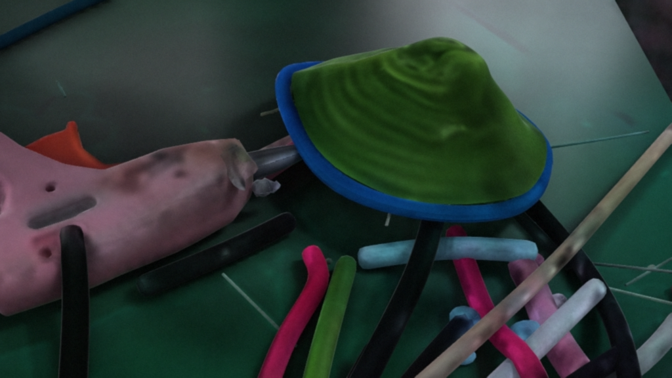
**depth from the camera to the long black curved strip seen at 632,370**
25.3 centimetres.

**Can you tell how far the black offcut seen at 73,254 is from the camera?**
25.5 centimetres.

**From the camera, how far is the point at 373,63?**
32.0 centimetres.

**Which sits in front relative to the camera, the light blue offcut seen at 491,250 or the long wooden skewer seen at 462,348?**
The long wooden skewer.

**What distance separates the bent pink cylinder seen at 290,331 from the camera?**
26.5 centimetres.

